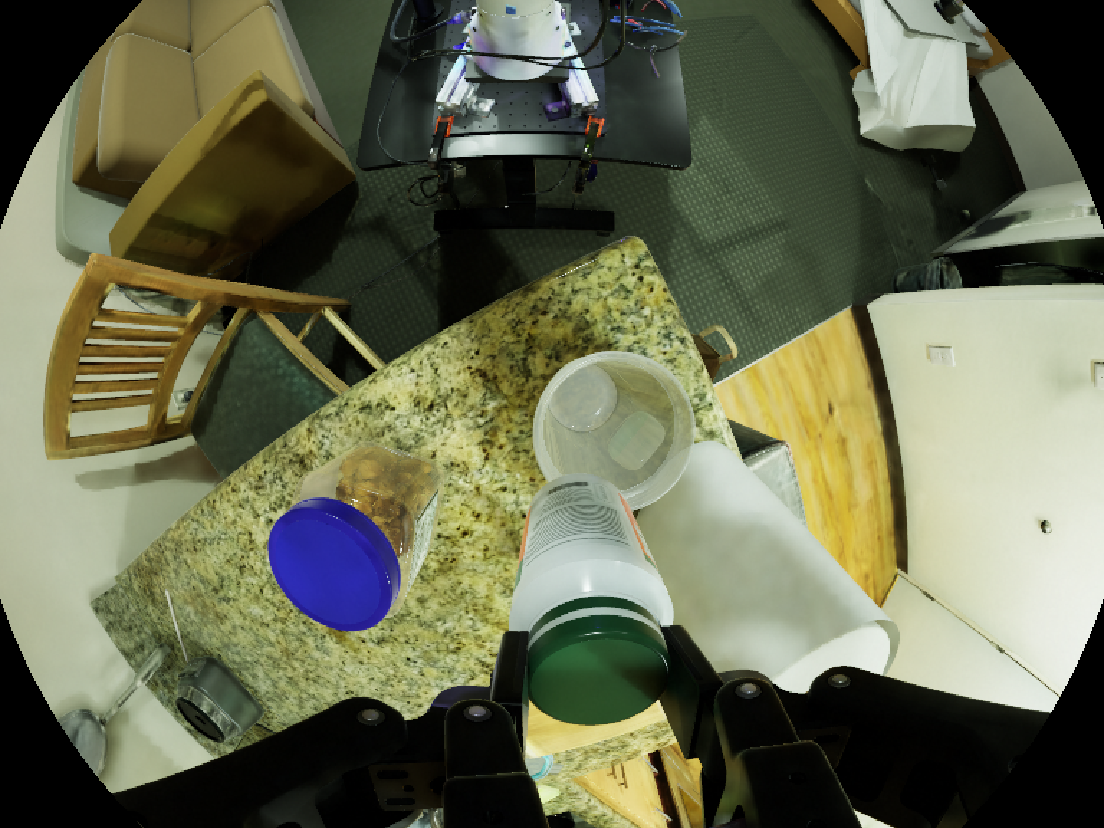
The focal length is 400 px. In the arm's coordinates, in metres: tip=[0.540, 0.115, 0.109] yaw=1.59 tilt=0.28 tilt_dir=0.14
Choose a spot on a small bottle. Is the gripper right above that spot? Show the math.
Small bottle: at (568, 534)
Spot straight below the gripper: (570, 531)
Offset right in the picture ≈ -0.005 m
Offset up in the picture ≈ 0.029 m
Picture right, in the arm's axes = (cos(yaw), sin(yaw)) = (cos(1.59), sin(1.59)) = (-0.019, 1.000)
Picture up, in the arm's axes = (-sin(yaw), cos(yaw)) = (-1.000, -0.019)
Move = offset right × picture right + offset up × picture up = -0.005 × (-0.019, 1.000) + 0.029 × (-1.000, -0.019) = (-0.029, -0.006) m
New position = tip + move = (0.540, 0.115) + (-0.029, -0.006) = (0.511, 0.109) m
Length of the move = √((-0.029)² + (-0.006)²) = 0.030 m
Lined up (within 0.02 m)? 0.030 ≥ 0.02, so no
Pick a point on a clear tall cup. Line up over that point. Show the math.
Clear tall cup: at (582, 419)
Spot straight below the gripper: (570, 531)
Offset right in the picture ≈ 0.032 m
Offset up in the picture ≈ 0.011 m
Picture right, in the arm's axes = (cos(yaw), sin(yaw)) = (cos(1.59), sin(1.59)) = (-0.019, 1.000)
Picture up, in the arm's axes = (-sin(yaw), cos(yaw)) = (-1.000, -0.019)
Move = offset right × picture right + offset up × picture up = 0.032 × (-0.019, 1.000) + 0.011 × (-1.000, -0.019) = (-0.012, 0.032) m
New position = tip + move = (0.540, 0.115) + (-0.012, 0.032) = (0.528, 0.147) m
Length of the move = √((-0.012)² + 0.032²) = 0.034 m
Already lined up (within 0.02 m)? 0.034 ≥ 0.02, so no
